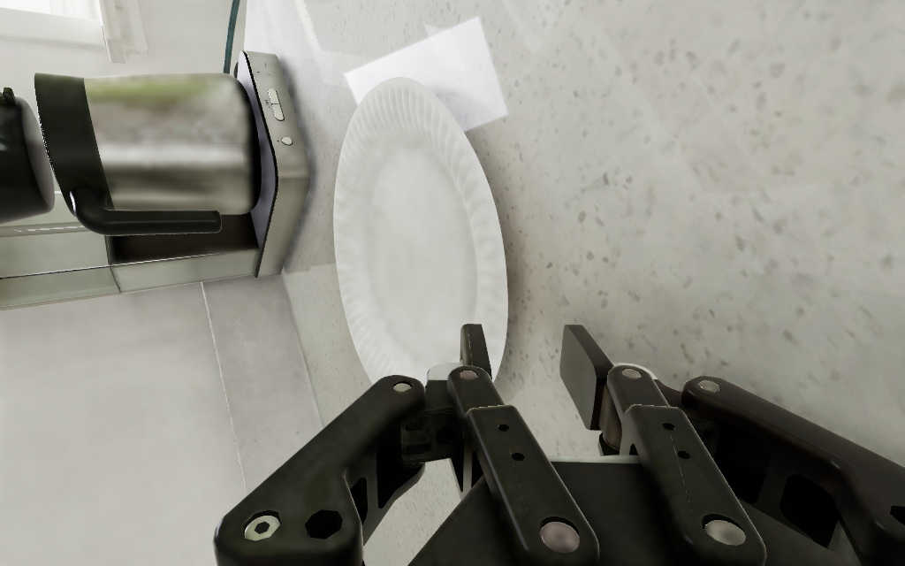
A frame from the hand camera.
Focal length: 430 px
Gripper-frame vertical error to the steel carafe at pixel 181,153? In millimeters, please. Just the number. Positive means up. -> 66
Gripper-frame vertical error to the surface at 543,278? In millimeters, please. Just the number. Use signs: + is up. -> 15
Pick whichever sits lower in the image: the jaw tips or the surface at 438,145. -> the jaw tips
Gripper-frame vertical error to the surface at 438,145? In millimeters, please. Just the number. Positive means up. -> 73
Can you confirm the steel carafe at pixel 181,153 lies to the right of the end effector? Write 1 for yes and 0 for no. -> 0
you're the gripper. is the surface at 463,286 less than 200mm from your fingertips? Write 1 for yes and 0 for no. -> 1
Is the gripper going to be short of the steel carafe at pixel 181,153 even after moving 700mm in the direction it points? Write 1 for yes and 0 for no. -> 0
